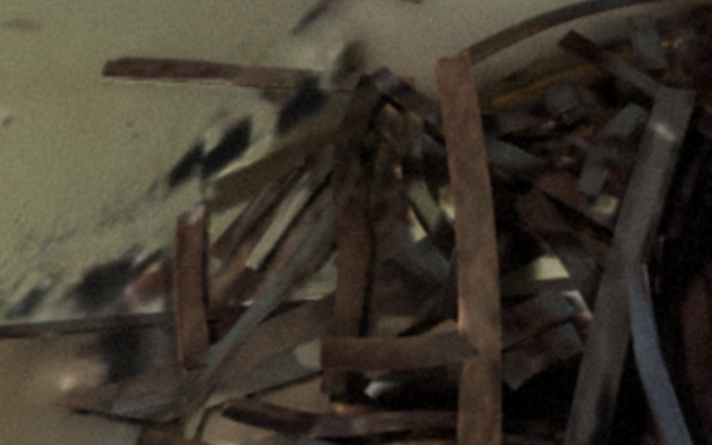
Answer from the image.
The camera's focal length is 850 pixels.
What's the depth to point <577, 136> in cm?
25.9 centimetres
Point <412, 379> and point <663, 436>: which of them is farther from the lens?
point <412, 379>
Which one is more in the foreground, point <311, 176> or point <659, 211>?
point <659, 211>
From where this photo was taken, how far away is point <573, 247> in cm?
21.9 centimetres
